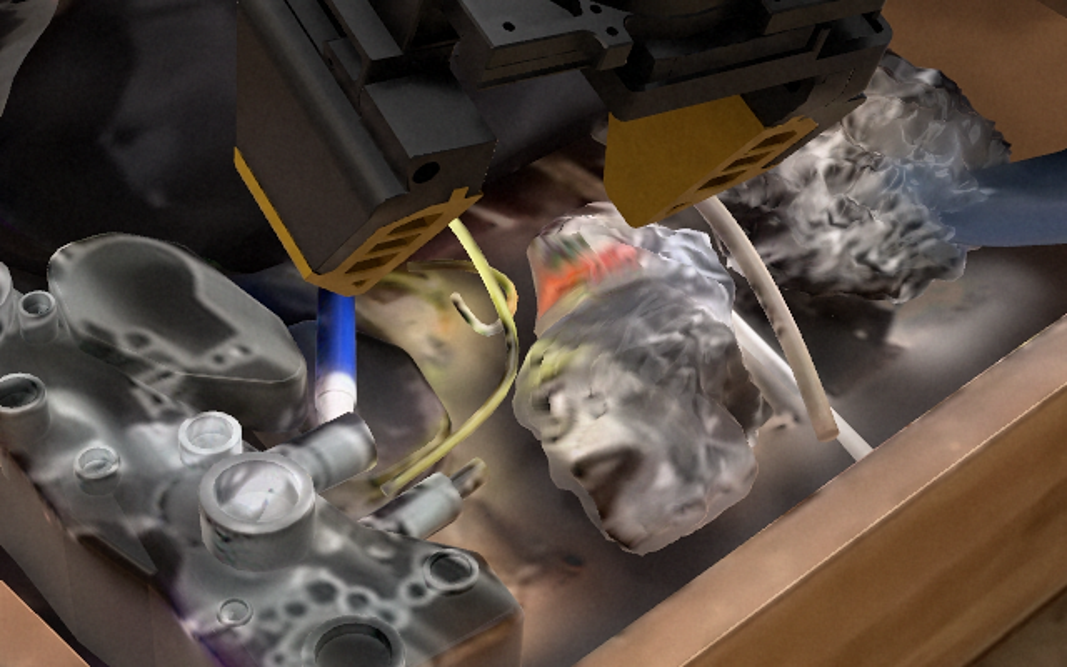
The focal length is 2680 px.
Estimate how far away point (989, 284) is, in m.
0.810
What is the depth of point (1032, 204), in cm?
78.9
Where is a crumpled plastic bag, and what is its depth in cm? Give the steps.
Location: (637, 392)
Endpoints: (513, 410), (738, 341)
Size in pixels = sqrt((738 - 513)^2 + (410 - 341)^2) = 235 px
Real size ≈ 6.7 cm
Distance from the camera = focal length * real size / size in pixels = 2680 * 6.7 / 235 = 76.4 cm
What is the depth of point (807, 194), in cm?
79.2
